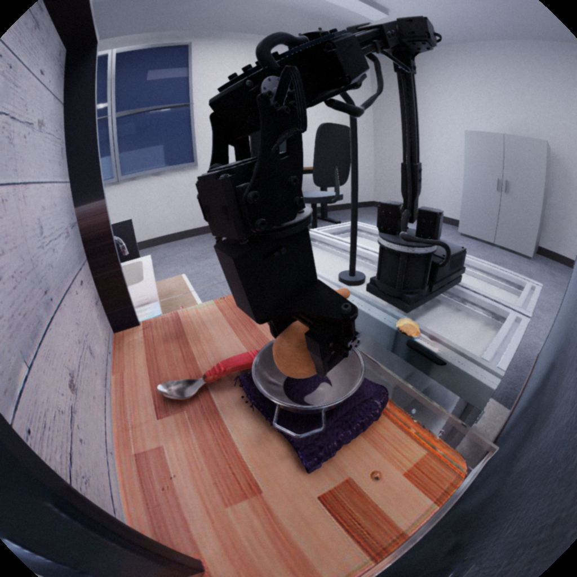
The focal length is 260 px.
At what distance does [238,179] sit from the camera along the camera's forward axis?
0.333 feet

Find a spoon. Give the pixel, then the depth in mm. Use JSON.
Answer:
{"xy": [242, 359], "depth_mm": 256}

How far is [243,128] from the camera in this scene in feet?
0.376

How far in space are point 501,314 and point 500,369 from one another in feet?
0.562

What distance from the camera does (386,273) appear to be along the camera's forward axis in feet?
1.235

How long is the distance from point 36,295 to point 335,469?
0.250 m

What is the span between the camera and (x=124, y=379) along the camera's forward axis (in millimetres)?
247

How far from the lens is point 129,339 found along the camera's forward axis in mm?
315

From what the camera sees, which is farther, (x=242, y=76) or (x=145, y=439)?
(x=145, y=439)

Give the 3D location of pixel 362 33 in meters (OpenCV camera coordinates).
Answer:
(0.062, -0.213, 0.139)

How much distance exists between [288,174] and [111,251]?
29.3 cm

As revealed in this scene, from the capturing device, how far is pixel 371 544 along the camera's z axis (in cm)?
10.4

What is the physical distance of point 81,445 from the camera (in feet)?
0.387

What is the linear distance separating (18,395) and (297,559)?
0.600 feet

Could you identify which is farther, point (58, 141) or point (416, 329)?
point (416, 329)

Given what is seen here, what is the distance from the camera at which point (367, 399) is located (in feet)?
0.683

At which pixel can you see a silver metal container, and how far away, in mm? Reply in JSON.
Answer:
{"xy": [349, 377], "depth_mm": 222}

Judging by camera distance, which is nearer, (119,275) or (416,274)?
(119,275)

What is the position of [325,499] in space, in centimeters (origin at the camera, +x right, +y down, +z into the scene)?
(2.6, 14.5, 13.9)
